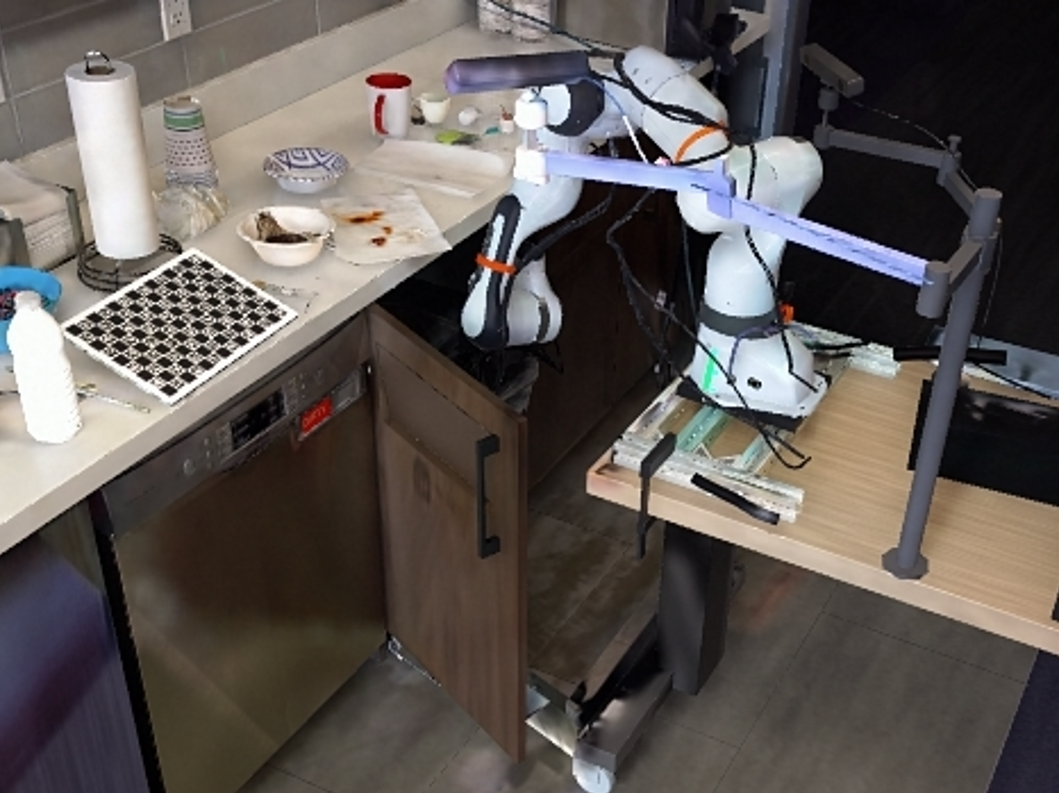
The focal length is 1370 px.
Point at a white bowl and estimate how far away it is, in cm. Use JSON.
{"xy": [294, 216], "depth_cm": 231.2}
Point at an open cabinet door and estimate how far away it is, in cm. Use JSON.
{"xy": [439, 616], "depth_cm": 245.9}
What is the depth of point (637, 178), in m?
1.605
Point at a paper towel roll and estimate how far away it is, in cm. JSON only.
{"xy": [107, 164], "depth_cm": 205.3}
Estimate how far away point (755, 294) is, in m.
2.079
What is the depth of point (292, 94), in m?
2.831
